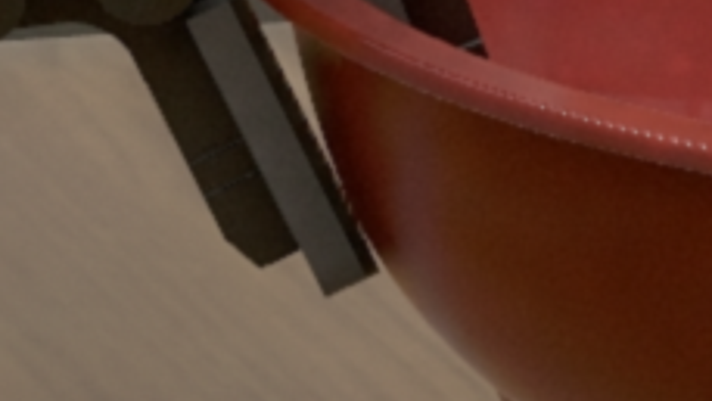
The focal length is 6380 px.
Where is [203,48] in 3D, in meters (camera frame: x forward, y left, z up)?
(0.683, 0.016, 0.016)

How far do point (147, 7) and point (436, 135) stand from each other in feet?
0.118

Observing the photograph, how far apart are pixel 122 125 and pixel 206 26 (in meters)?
0.277

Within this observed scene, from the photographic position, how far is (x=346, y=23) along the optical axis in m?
0.664

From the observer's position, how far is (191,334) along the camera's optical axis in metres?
0.870

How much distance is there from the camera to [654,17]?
2.530ft

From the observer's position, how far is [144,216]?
3.010 feet

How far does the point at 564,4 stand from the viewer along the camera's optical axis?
2.510ft

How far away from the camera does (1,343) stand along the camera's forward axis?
0.862 m

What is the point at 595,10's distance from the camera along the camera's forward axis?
30.21 inches

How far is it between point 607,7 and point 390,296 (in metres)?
0.128

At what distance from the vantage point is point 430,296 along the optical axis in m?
0.687

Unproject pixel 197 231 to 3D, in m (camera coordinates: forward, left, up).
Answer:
(0.912, 0.023, -0.004)

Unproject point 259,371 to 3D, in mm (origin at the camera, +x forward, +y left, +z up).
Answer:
(857, 13, -23)

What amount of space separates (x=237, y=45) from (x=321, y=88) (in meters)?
0.012

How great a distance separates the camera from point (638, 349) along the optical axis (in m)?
0.662
